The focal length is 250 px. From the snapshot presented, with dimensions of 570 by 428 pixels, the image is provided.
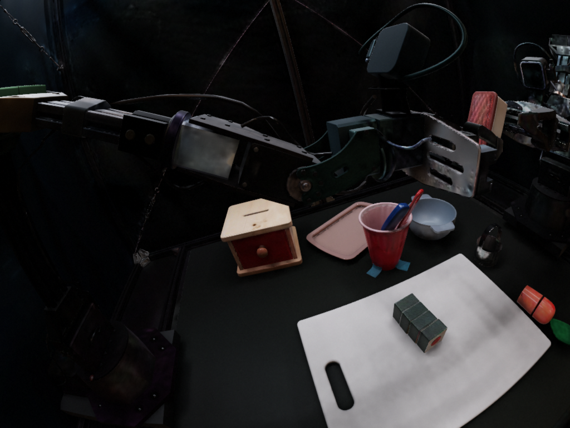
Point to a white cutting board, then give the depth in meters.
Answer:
(477, 330), 0.262 meters

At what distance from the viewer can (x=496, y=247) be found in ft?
1.205

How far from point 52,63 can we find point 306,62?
2.340 ft

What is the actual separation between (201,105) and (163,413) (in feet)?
2.084

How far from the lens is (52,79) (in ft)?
1.204

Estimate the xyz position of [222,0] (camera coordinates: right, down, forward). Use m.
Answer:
(-0.154, -0.525, 0.428)

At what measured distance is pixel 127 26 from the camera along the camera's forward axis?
0.402 m

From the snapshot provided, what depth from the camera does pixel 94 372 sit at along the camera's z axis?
0.725 ft

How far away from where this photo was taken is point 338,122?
179 millimetres

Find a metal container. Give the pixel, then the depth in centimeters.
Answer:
[495,246], 37.1 centimeters

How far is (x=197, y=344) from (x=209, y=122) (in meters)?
0.395

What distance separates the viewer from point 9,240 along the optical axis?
5.93 inches

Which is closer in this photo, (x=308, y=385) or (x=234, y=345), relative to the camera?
(x=308, y=385)

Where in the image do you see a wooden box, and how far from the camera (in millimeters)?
[270,230], 480 millimeters

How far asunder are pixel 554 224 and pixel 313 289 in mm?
565

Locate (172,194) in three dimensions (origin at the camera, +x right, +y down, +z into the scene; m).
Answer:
(-0.313, -0.053, 0.631)

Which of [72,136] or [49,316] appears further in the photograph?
[72,136]

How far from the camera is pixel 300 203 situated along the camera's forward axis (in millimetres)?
184

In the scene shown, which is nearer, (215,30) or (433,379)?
(433,379)

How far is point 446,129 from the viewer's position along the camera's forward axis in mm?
151

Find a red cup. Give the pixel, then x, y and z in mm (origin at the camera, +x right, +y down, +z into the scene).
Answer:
(377,242), at (161, 50, 405)
